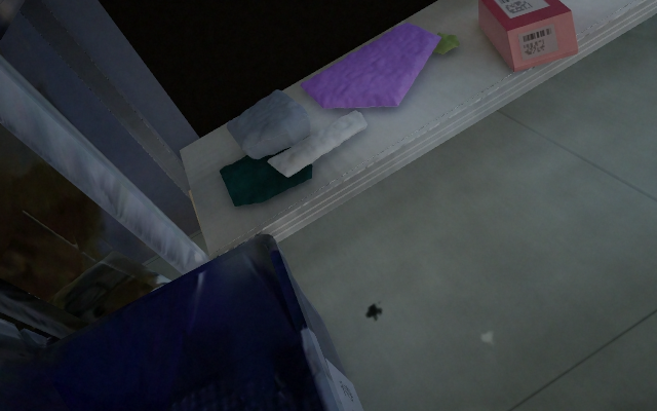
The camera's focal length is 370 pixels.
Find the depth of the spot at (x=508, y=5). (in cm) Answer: About 73.1 cm
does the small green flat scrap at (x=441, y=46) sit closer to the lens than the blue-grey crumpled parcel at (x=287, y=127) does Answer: No
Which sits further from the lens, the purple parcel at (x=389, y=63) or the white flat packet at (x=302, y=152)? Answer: The purple parcel
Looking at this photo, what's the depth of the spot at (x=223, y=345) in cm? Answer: About 74.2 cm
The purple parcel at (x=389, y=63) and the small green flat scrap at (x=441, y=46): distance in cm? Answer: About 11.8 cm
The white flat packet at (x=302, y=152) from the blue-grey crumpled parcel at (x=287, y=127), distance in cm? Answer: About 5.2 cm
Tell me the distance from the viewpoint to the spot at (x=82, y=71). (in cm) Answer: About 73.2 cm
